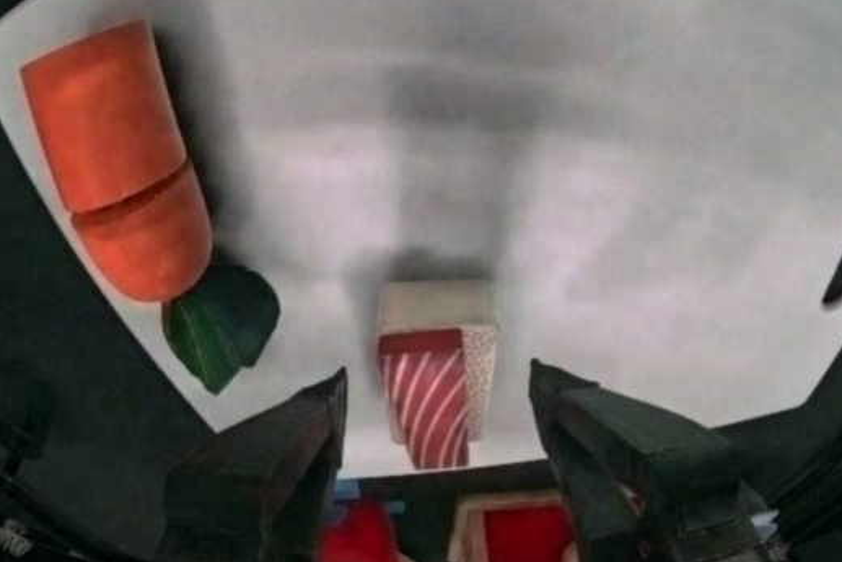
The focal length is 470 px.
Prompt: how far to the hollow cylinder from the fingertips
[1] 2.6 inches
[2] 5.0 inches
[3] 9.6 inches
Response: 3

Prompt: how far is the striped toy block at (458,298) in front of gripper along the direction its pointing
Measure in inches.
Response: 0.5 inches

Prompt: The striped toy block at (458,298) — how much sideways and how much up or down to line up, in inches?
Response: Right: 0.3 inches and up: 0.7 inches

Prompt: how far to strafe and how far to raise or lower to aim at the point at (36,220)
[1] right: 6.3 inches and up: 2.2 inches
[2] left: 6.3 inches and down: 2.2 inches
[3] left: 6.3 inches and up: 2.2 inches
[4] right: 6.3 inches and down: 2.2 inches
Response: 3

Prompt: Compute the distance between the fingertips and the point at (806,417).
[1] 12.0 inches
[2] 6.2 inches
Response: 1

